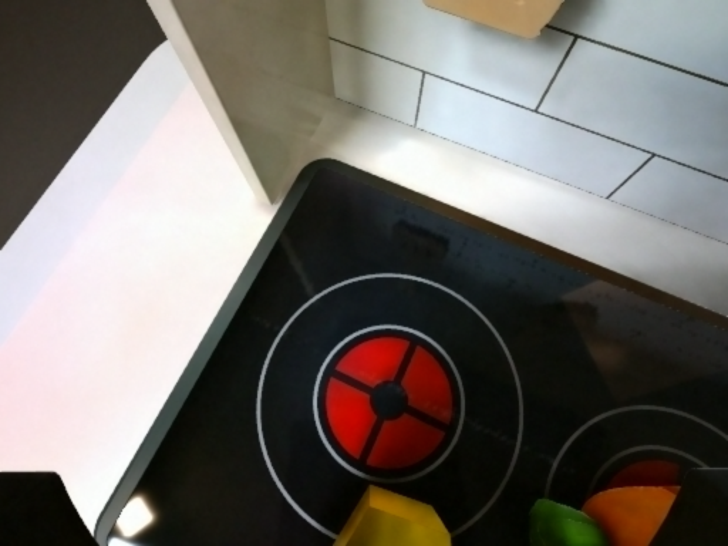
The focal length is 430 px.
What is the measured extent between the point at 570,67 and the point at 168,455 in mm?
209

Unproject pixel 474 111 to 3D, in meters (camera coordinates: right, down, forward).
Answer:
(0.049, -0.072, 0.192)

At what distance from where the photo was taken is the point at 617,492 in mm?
144

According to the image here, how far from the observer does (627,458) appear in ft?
0.546

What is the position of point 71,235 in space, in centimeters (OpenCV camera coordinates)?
(-13.8, -1.8, 20.4)

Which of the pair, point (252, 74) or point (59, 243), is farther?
point (59, 243)

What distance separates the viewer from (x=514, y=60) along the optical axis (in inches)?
6.31

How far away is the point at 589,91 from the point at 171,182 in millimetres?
186

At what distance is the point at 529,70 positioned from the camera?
0.529 feet

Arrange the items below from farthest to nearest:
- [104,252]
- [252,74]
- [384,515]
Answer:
[104,252] > [252,74] > [384,515]

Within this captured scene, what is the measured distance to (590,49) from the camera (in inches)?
5.67

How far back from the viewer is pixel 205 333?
0.186m

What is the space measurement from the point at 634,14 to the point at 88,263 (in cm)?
23.1

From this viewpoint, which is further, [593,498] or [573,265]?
[573,265]

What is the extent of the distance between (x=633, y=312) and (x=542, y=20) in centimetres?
12.6

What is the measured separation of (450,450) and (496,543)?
3.5 cm

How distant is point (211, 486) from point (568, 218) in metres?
0.192

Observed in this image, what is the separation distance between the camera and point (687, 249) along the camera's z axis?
0.196 m

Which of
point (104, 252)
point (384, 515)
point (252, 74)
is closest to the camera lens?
point (384, 515)

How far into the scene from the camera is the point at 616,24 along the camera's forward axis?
0.134 meters

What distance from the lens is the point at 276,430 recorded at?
0.565 ft

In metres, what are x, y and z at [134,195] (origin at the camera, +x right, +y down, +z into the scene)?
(-0.112, -0.038, 0.210)

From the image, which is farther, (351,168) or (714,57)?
(351,168)
